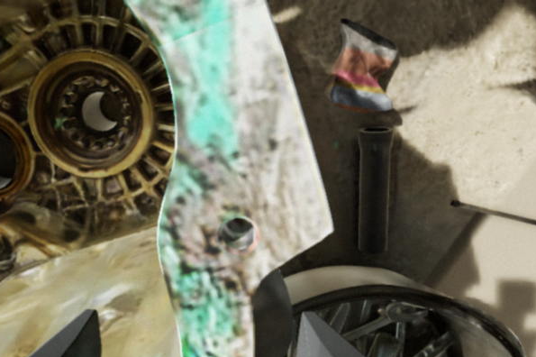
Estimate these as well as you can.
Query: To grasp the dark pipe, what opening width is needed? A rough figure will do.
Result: Around 3 cm.
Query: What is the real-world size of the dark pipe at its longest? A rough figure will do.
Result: Around 14 cm.
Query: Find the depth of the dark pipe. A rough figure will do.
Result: Around 51 cm.
